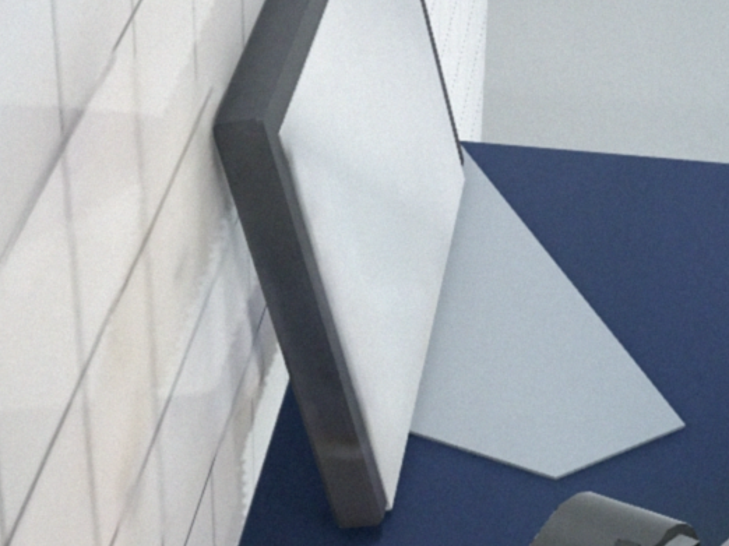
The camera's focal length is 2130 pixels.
From the lens, the grey board at (500, 337) is about 1.264 m away.
Between the spot at pixel (548, 538) and the small monitor at (342, 97), the one lying at greater depth is the small monitor at (342, 97).
The camera sees the spot at pixel (345, 85) at a depth of 1.140 m.
The small monitor at (342, 97) and the grey board at (500, 337) are 0.209 m apart.
The spot at pixel (397, 137) sits 1.240 m from the camera.
The picture puts the spot at pixel (597, 421) at a depth of 1.197 m.
